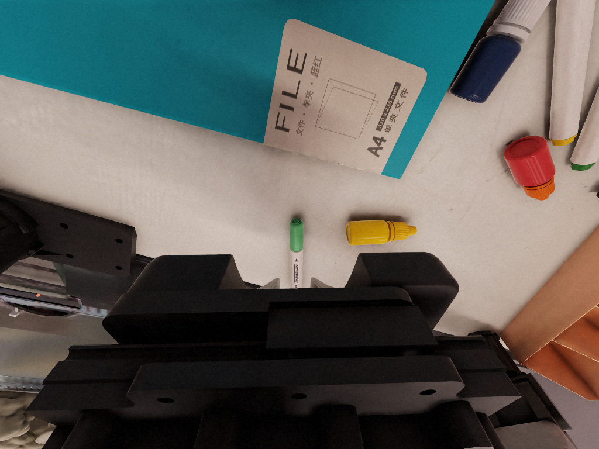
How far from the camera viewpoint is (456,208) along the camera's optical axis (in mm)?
196

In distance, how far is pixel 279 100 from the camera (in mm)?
120

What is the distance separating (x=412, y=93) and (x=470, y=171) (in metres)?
0.093

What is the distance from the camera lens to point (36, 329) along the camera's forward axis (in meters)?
0.304

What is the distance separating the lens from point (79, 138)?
0.485ft

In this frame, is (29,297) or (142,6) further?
(29,297)

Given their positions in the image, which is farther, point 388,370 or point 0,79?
point 0,79

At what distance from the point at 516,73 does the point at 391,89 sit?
0.274 feet

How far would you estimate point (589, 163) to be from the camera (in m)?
0.159

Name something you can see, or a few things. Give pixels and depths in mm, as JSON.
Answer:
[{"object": "white pen", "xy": [565, 52], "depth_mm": 120}, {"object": "red dropper bottle", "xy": [518, 155], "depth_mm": 150}, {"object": "yellow bottle", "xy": [371, 229], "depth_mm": 185}, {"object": "small dark blue bottle", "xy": [498, 40], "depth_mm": 109}]

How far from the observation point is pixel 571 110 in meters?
0.136

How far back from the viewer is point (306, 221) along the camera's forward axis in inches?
7.83

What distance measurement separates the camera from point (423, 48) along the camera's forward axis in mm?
112

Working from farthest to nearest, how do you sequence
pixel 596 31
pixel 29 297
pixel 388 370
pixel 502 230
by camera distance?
1. pixel 29 297
2. pixel 502 230
3. pixel 596 31
4. pixel 388 370

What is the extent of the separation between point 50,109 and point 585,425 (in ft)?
2.925

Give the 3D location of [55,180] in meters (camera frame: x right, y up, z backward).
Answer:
(-0.185, 0.033, -0.166)

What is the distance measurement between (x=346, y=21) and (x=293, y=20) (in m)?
0.025

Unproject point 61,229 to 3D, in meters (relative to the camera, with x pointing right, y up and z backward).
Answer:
(-0.201, -0.004, -0.185)
